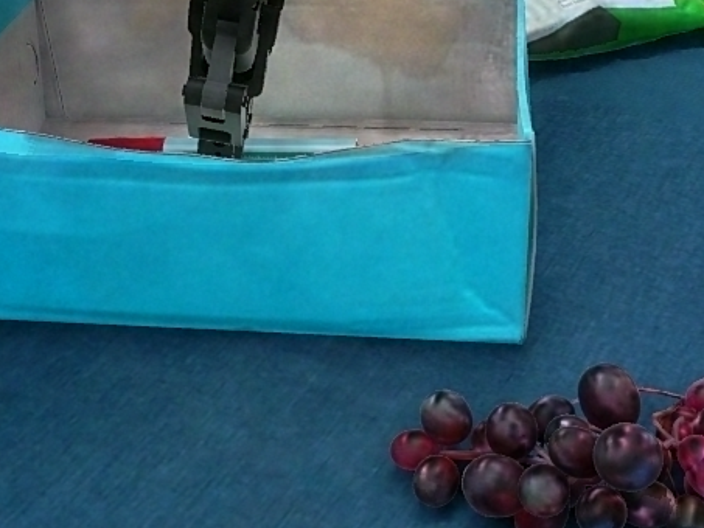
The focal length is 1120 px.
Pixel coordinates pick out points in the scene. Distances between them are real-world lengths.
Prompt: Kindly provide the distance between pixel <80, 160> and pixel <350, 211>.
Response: 11.3 cm

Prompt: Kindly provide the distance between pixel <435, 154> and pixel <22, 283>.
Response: 20.1 cm

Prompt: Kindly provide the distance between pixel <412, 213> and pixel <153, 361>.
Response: 13.5 cm

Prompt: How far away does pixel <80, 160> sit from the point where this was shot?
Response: 46.0 cm

